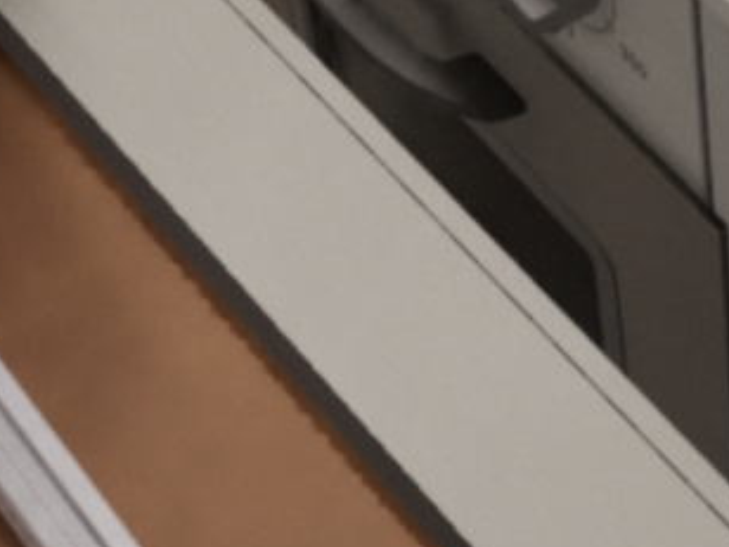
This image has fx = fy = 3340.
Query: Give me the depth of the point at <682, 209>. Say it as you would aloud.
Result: Ninety-eight centimetres
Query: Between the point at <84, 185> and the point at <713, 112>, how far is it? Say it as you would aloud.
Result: Eighteen centimetres
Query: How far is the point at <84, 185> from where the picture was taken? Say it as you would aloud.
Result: Ninety-two centimetres
